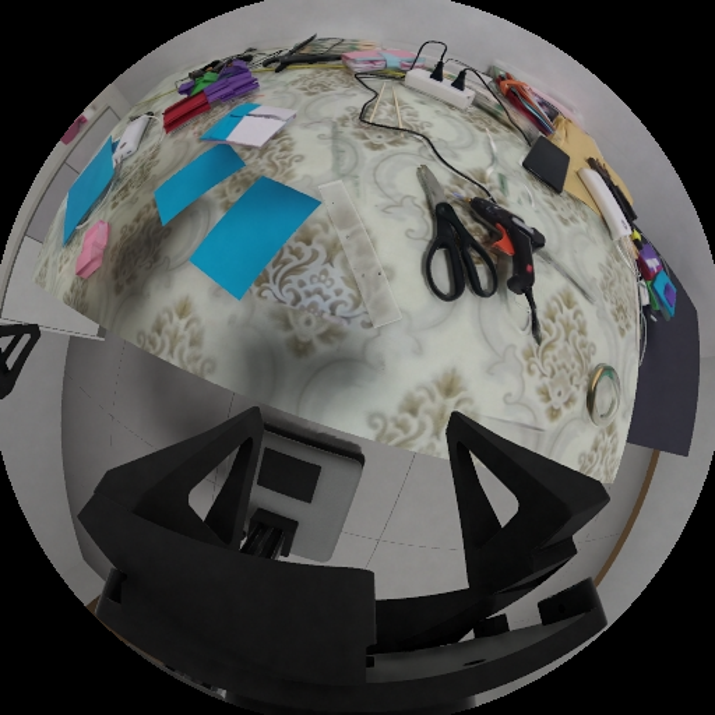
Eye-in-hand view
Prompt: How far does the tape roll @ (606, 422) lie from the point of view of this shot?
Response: It's roughly 23.8 cm from the lens.

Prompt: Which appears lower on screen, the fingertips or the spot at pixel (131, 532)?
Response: In the 2D image, the spot at pixel (131, 532) appears lower than the fingertips.

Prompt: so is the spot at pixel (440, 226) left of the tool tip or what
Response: No.

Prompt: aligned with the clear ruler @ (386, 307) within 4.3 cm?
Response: Yes.

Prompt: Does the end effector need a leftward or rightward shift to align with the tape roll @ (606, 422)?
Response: Looks like right.

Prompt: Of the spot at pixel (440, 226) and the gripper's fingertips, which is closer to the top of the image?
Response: The spot at pixel (440, 226) is closer to the top edge than the gripper's fingertips.

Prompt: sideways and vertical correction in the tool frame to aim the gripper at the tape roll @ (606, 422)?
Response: The gripper should go 37.0 cm to the right and 11.8 cm down.

